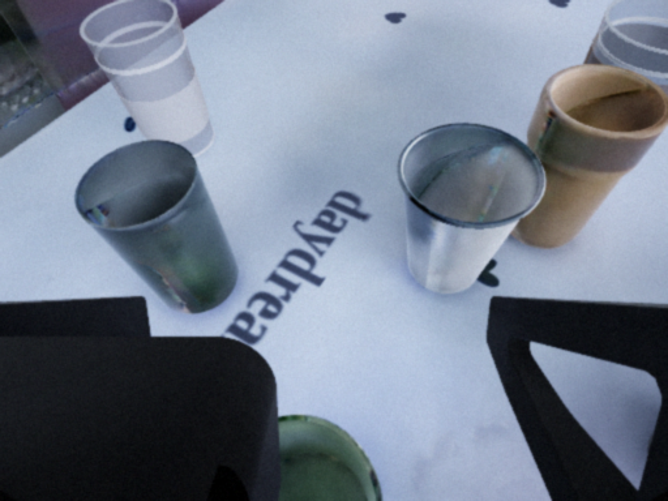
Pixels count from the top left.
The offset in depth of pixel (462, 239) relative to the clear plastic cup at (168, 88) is -109 millimeters.
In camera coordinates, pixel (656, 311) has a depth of 61 millimeters.
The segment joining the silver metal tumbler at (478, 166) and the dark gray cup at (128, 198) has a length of 235 millimeters.
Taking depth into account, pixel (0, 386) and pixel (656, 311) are 81 millimeters apart.
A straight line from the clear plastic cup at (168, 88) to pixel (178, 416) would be 369 millimeters long.
